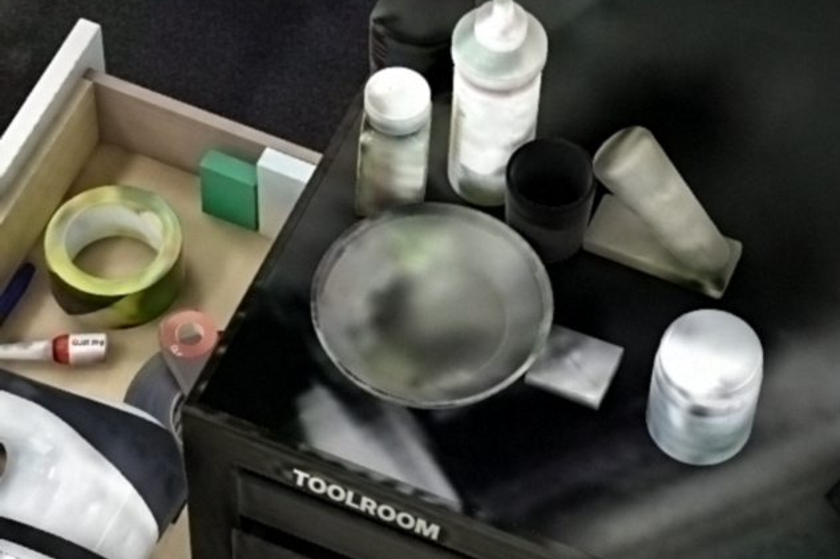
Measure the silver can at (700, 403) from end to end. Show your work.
Actual span ≈ 9.3 cm
Endpoints: (689, 463), (720, 310)
Span in the image = √((720 − 689)² + (463 − 310)²) = 156 px
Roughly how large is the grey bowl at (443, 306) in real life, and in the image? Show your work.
Actual span ≈ 14.1 cm
Endpoints: (311, 305), (552, 305)
Span in the image = 552 − 311 = 241 px
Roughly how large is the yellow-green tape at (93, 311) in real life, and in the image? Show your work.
Actual span ≈ 11.9 cm
Endpoints: (107, 186), (123, 329)
Span in the image = √((123 − 107)² + (329 − 186)²) = 144 px
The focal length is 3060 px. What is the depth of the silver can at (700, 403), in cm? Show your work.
Depth = focal length × actual span / span in the image = 3060 × 9.3 / 156 = 182.4 cm
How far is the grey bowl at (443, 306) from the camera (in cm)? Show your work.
Depth = focal length × actual span / span in the image = 3060 × 14.1 / 241 = 179.0 cm
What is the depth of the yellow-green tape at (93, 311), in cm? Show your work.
Depth = focal length × actual span / span in the image = 3060 × 11.9 / 144 = 252.9 cm
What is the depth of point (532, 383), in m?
1.78
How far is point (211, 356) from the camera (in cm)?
178.5
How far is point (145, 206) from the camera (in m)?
2.47
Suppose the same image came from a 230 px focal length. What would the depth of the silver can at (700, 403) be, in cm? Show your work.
Depth = focal length × actual span / span in the image = 230 × 9.3 / 156 = 13.7 cm
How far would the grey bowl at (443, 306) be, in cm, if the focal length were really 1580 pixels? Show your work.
Depth = focal length × actual span / span in the image = 1580 × 14.1 / 241 = 92.4 cm
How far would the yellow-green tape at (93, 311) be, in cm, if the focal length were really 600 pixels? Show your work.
Depth = focal length × actual span / span in the image = 600 × 11.9 / 144 = 49.6 cm
